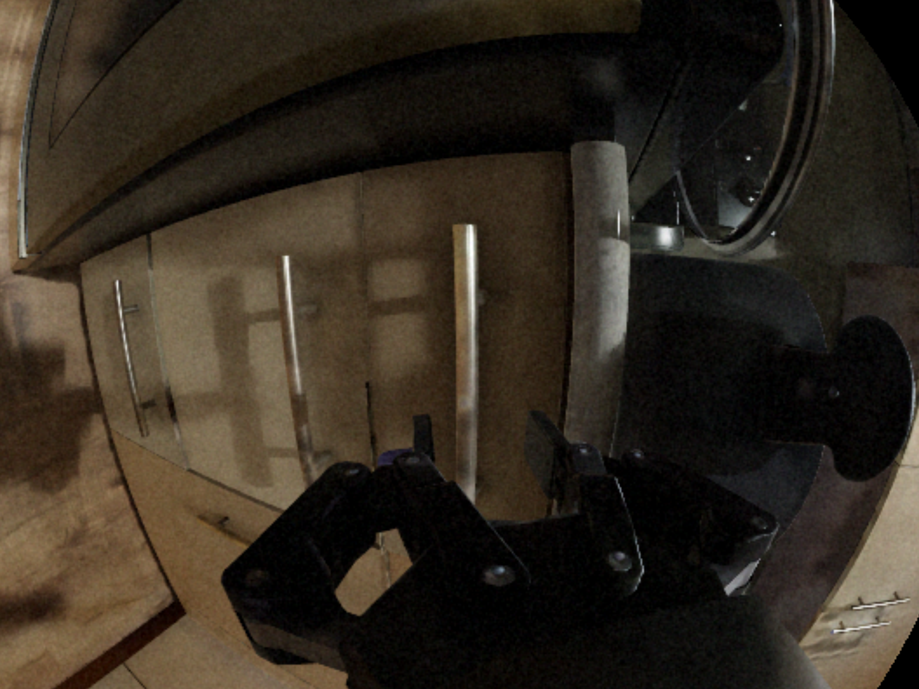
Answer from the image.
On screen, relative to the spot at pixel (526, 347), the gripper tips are lower.
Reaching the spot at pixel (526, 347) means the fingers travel 1.5 inches right, 1.0 inches up and 2.4 inches forward.
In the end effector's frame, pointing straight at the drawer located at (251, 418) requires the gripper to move down.
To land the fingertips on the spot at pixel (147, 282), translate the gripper 13.0 inches left, 2.6 inches up and 9.4 inches forward.
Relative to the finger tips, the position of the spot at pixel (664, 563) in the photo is lower.
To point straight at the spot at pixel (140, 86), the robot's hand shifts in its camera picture up.
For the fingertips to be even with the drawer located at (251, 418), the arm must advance 6.7 inches.
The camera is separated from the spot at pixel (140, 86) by 5.7 inches.
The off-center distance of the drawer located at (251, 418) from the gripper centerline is 7.0 inches left.
